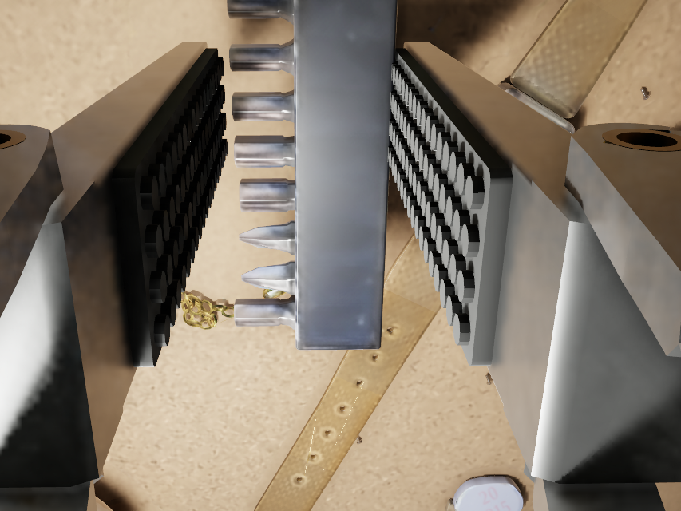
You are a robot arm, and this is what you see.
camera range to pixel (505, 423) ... 206 mm.
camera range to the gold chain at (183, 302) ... 183 mm.
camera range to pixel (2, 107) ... 163 mm.
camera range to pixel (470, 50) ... 165 mm.
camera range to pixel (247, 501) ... 212 mm.
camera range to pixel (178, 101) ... 89 mm.
